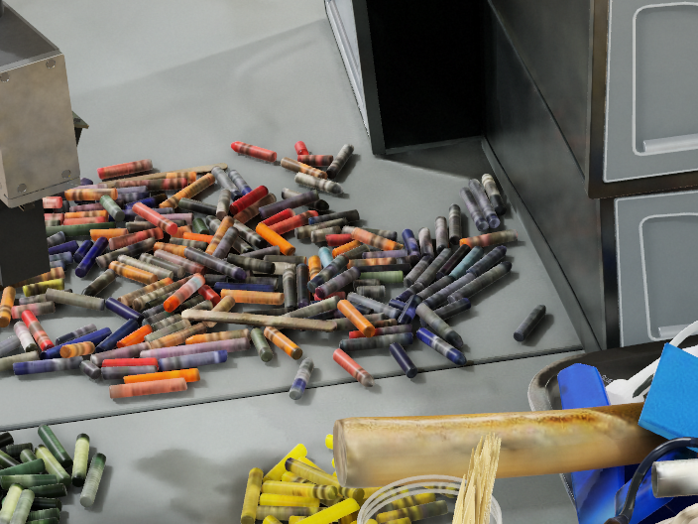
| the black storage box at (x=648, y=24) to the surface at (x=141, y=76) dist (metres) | 0.63 |
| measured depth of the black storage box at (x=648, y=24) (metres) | 1.32 |
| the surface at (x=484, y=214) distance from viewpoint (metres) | 1.64 |
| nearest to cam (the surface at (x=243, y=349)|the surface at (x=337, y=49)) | surface at (x=243, y=349) |
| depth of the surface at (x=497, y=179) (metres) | 1.69 |
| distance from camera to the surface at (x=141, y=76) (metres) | 1.86 |
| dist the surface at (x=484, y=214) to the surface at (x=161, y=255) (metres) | 0.22 |
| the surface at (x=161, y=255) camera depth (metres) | 1.62 |
